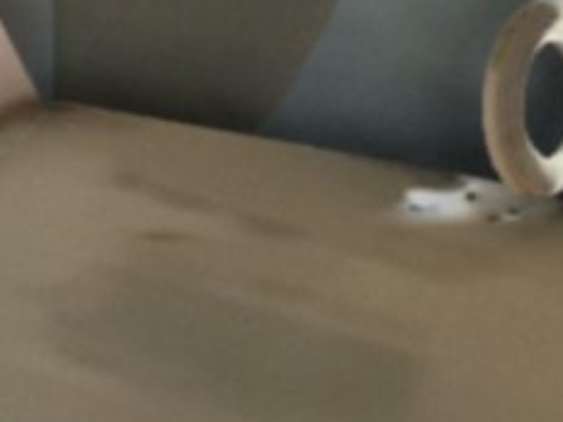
distance camera the spot at <476, 277>
Options: 77.9 centimetres | 54.8 centimetres

77.9 centimetres

Distance of the spot at <467, 236> from the lens?
Options: 78.8 centimetres | 41.9 centimetres | 147.9 centimetres | 277.9 centimetres

78.8 centimetres

the depth at the spot at <280, 175>?
Options: 79.5 centimetres | 47.0 centimetres

79.5 centimetres

How far does the spot at <260, 221> lie from the point of view of this shot?
Options: 78.4 centimetres | 37.9 centimetres | 162.0 centimetres | 334.9 centimetres

78.4 centimetres

